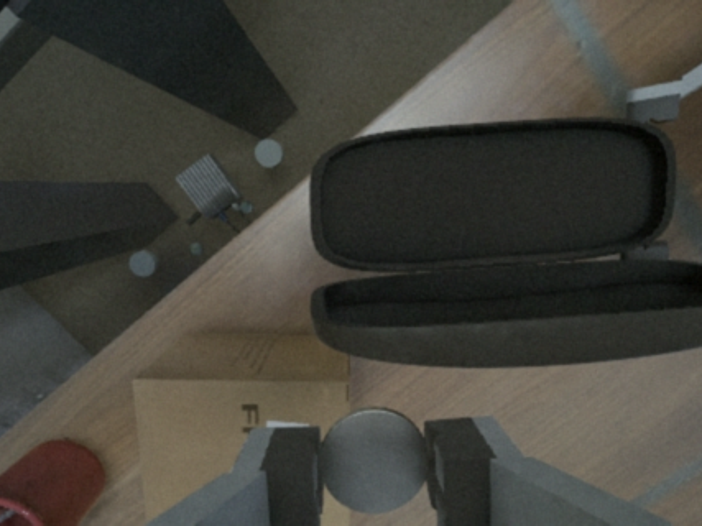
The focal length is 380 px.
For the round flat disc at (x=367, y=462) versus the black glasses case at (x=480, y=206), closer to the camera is the round flat disc.
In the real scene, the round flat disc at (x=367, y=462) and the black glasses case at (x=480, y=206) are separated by 134 millimetres, point to point.
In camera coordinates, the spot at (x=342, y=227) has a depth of 175 millimetres.
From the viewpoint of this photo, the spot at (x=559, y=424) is 367 millimetres away.
